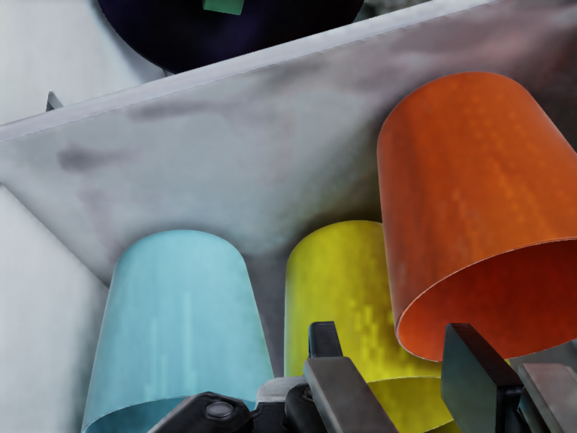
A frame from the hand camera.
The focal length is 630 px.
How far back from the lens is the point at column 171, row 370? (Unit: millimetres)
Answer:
It's 226 mm away.
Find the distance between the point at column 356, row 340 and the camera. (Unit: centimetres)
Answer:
24.1 cm.
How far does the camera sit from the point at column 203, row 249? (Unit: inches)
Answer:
Its depth is about 10.6 in.
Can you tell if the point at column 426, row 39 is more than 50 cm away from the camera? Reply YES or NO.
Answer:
NO.
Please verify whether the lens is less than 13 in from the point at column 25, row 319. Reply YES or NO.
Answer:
YES.
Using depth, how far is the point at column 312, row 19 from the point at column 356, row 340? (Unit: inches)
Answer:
It comes to 10.9 in.
